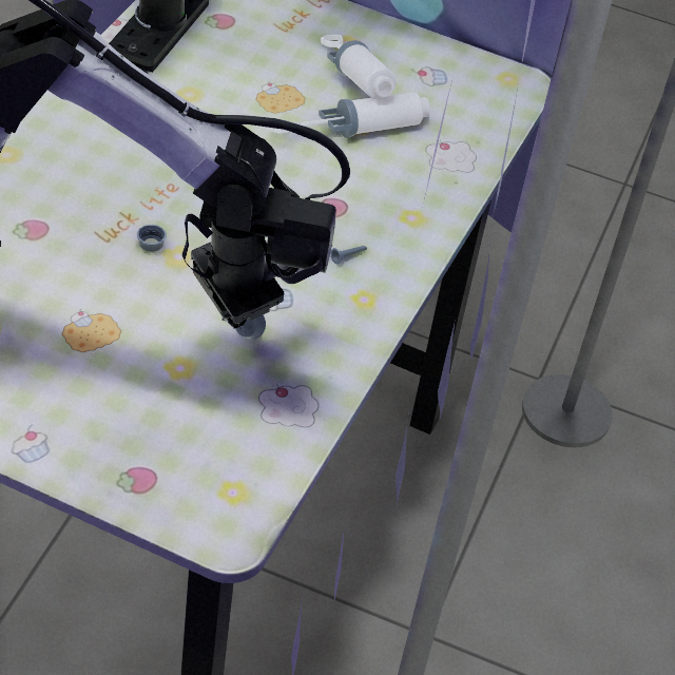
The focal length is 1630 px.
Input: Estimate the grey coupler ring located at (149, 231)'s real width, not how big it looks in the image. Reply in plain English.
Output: The true width of the grey coupler ring located at (149, 231) is 0.03 m.
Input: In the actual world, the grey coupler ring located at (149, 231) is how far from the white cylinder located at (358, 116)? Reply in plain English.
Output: The grey coupler ring located at (149, 231) and the white cylinder located at (358, 116) sit about 0.34 m from each other.
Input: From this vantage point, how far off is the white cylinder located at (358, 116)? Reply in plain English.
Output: The white cylinder located at (358, 116) is at a depth of 2.15 m.
